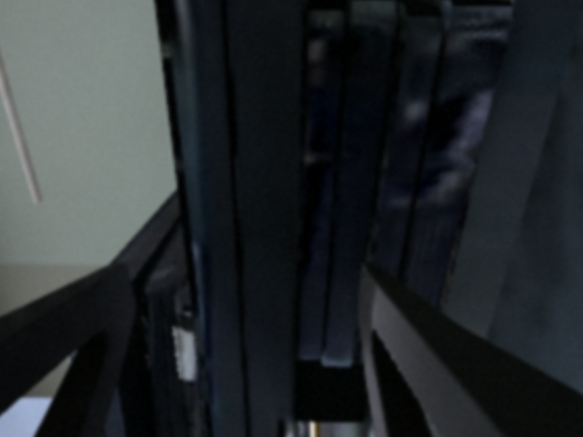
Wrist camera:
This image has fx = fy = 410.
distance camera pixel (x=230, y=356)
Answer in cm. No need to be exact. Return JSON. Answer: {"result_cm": 11}
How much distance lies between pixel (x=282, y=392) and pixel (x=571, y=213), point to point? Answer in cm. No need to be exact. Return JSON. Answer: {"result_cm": 27}
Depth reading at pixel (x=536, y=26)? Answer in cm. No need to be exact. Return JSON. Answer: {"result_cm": 11}
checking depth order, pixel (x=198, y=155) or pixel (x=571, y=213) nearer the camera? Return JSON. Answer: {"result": "pixel (x=198, y=155)"}
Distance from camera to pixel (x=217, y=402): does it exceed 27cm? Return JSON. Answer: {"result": false}
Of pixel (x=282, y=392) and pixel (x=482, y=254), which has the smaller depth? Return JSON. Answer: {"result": "pixel (x=282, y=392)"}
